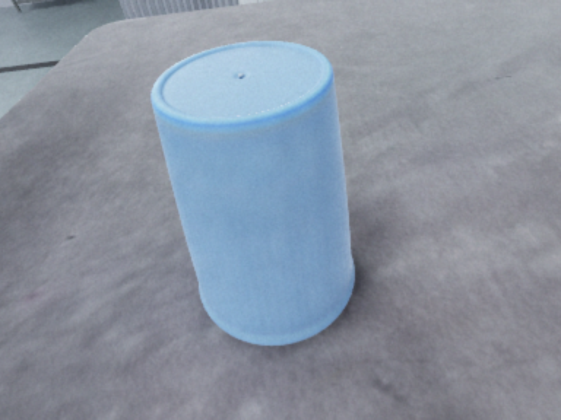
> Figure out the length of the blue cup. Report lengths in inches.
It's 4.8 inches long.
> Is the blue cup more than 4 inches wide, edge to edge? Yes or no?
No
